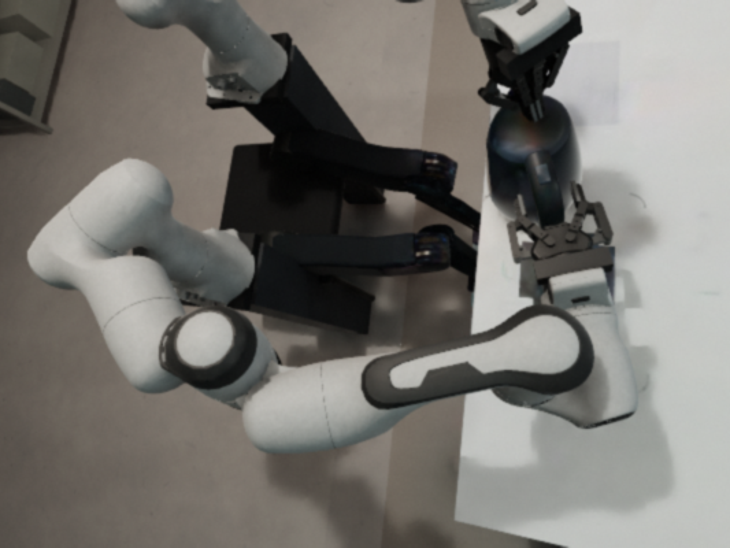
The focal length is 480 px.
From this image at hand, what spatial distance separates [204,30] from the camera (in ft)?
3.125

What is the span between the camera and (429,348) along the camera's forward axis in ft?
1.787

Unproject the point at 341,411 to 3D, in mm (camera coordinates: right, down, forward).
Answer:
(-28, 163, 566)

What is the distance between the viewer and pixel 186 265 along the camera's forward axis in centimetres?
88.2

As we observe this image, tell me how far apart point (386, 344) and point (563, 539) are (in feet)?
3.257

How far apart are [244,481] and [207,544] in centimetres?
27.2

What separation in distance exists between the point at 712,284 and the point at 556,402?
391 millimetres

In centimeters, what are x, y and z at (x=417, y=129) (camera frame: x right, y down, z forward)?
(20.0, -55.8, 184.8)

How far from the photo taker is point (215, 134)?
2.191 meters

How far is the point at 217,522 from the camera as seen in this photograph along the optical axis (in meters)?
1.795

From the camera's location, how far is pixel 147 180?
0.716 meters

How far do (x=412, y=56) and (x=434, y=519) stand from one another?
1.706m

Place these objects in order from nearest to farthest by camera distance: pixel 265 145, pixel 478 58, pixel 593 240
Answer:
pixel 593 240 → pixel 265 145 → pixel 478 58

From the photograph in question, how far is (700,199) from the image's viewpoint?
0.798m

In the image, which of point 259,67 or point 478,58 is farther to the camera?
point 478,58

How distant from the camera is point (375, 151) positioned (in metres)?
1.239

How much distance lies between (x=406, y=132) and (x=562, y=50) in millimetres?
1274

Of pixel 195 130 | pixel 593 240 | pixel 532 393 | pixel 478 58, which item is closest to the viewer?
pixel 532 393

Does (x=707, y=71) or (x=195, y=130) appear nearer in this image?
(x=707, y=71)

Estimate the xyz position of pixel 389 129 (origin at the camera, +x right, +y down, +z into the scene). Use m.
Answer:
(0.096, -0.570, 1.889)

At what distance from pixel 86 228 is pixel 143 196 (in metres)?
0.095

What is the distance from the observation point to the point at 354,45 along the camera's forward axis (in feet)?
6.662
